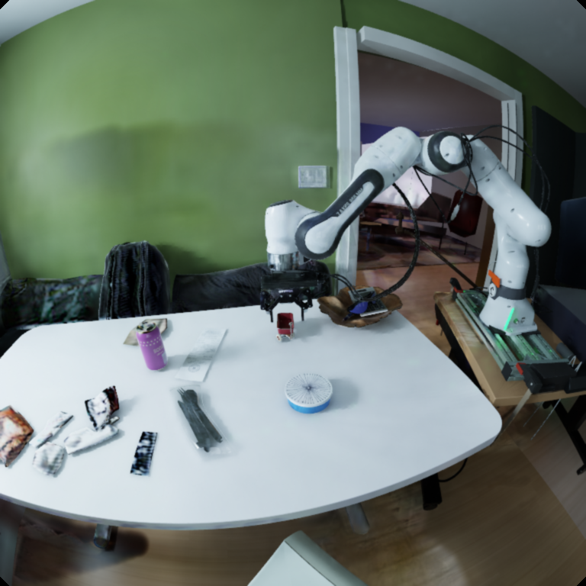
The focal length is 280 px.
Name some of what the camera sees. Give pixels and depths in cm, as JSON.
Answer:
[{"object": "white paper receipt", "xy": [204, 344], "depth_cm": 79.3}, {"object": "purple soda can", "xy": [149, 331], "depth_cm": 63.2}, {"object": "red toy cart", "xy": [284, 326], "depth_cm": 84.3}]

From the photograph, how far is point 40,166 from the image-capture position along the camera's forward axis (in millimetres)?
1058

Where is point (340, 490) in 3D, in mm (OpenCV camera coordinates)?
(80, 332, 387)

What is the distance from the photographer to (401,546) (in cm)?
71.5

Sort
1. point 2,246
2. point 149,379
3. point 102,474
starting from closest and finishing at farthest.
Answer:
point 102,474, point 149,379, point 2,246

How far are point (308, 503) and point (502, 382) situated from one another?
0.563m

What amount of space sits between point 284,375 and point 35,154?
1.857 metres

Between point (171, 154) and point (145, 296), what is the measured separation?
29.75 inches

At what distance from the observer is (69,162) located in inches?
43.71

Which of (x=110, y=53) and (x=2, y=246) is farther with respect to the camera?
(x=2, y=246)

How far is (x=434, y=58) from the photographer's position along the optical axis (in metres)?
1.168

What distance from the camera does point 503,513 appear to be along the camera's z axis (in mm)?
716

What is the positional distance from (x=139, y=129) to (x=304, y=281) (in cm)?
127.5

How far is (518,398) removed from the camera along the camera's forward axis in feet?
1.670

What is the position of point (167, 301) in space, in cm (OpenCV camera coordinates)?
(-57.1, 4.0, 119.2)

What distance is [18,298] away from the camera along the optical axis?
1108 mm

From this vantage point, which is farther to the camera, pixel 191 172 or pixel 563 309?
pixel 191 172

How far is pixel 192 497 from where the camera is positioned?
1.198 ft
